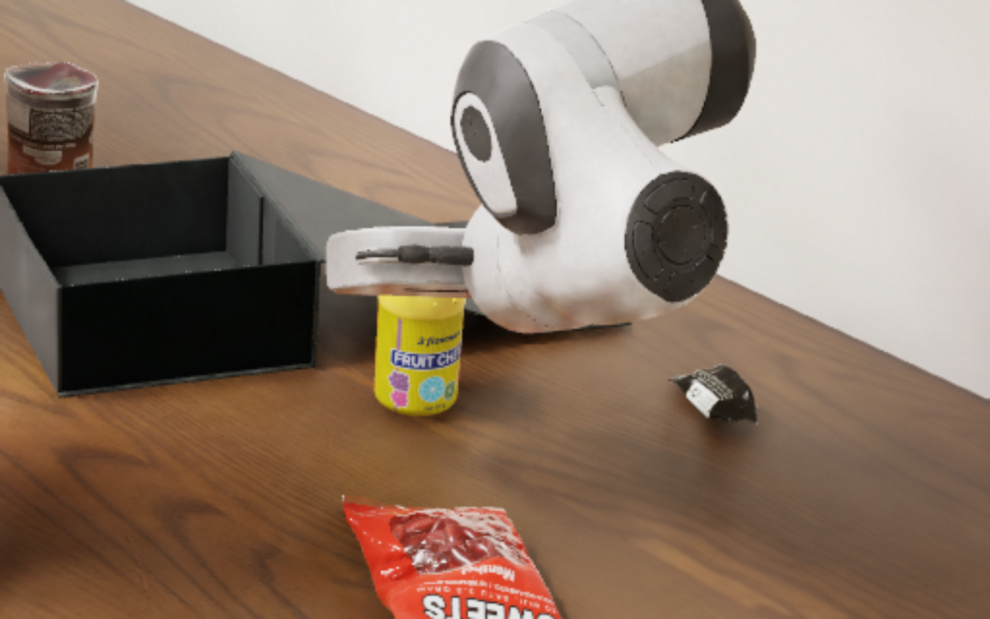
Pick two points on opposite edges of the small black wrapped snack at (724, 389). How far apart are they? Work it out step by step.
True size ≈ 3.7 cm
Edges: (701, 413), (739, 375)
Size in the image = √((739 − 701)² + (413 − 375)²) = 54 px
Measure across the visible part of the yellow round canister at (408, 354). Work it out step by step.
True size ≈ 5.6 cm
Edges: (375, 353), (460, 358)
Size in the image = √((460 − 375)² + (358 − 353)²) = 85 px
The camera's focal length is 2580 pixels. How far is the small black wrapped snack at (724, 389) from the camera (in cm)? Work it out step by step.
Depth = focal length × true size ÷ size in the image = 2580 × 3.7 ÷ 54 = 176.8 cm
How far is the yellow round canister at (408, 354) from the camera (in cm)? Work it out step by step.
Depth = focal length × true size ÷ size in the image = 2580 × 5.6 ÷ 85 = 170.0 cm
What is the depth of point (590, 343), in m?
1.852
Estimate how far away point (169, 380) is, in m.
1.747
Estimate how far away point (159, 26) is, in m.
2.399
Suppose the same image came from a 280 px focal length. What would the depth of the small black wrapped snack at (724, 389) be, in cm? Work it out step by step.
Depth = focal length × true size ÷ size in the image = 280 × 3.7 ÷ 54 = 19.2 cm
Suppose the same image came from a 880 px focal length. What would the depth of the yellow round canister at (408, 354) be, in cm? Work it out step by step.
Depth = focal length × true size ÷ size in the image = 880 × 5.6 ÷ 85 = 58.0 cm
